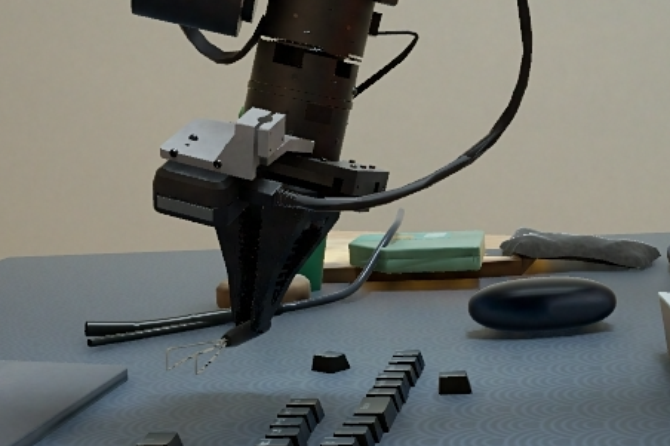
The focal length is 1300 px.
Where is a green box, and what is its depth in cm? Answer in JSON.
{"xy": [405, 257], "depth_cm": 105.1}
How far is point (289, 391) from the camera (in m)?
0.732
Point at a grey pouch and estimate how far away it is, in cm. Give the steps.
Location: (586, 246)
Edges: (505, 240), (656, 259)
Size in the image = √((656 − 505)² + (259 − 240)²) = 152 px
Physical size ≈ 12.8 cm
Distance from the camera = focal length × physical size ÷ size in the image = 1300 × 12.8 ÷ 152 = 109.5 cm
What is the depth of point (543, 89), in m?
2.277
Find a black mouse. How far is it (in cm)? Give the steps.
Location: (498, 301)
Edges: (468, 304), (616, 304)
Size in the image = 616 − 468 = 148 px
Physical size ≈ 9.6 cm
Distance from the camera = focal length × physical size ÷ size in the image = 1300 × 9.6 ÷ 148 = 84.3 cm
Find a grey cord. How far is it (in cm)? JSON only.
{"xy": [352, 289], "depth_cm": 102.5}
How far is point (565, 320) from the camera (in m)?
0.838
